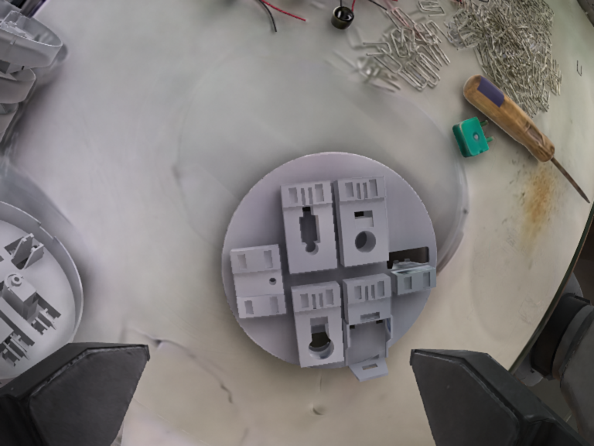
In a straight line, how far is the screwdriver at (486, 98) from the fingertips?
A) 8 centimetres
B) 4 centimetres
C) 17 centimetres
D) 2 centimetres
C) 17 centimetres
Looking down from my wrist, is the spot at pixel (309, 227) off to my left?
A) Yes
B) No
B) No
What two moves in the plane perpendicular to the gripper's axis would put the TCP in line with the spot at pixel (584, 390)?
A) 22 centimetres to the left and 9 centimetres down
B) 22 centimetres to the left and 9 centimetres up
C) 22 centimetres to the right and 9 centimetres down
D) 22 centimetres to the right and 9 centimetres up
C) 22 centimetres to the right and 9 centimetres down
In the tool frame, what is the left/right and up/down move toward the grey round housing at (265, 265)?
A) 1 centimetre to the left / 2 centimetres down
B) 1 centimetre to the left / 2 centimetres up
B) 1 centimetre to the left / 2 centimetres up
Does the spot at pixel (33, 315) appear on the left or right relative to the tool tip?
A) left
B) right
A) left
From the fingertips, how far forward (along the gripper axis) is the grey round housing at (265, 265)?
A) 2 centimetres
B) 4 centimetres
B) 4 centimetres
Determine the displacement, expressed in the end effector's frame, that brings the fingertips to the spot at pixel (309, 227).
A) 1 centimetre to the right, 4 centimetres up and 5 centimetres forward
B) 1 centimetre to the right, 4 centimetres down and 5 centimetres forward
A) 1 centimetre to the right, 4 centimetres up and 5 centimetres forward
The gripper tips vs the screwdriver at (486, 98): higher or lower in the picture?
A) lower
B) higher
A) lower
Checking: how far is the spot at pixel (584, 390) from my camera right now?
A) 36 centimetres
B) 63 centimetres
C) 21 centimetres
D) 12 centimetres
D) 12 centimetres
